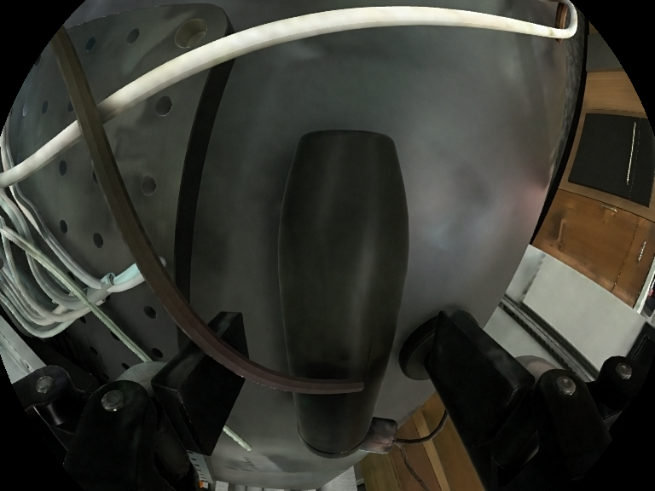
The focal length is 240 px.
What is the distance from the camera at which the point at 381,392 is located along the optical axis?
13.3cm

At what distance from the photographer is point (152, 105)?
0.050 m

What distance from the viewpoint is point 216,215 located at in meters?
0.081

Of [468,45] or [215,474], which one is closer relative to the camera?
[468,45]

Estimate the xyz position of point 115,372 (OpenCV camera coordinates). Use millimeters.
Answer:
(-125, 75, 86)

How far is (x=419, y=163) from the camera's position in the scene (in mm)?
83

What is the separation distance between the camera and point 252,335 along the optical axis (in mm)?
102

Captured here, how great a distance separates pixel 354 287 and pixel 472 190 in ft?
0.249

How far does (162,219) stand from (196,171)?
0.020 meters

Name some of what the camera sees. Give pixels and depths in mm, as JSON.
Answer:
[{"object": "black cylinder", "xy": [325, 240], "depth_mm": 51}]

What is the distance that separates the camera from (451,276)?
104mm

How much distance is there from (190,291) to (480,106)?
0.150 meters

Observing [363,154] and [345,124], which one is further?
[345,124]

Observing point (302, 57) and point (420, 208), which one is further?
point (420, 208)

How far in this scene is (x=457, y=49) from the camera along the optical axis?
65mm

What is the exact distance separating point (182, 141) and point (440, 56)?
0.099 m

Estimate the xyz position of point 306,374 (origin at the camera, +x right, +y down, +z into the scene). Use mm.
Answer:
(-7, 41, 68)

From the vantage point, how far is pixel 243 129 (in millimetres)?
71
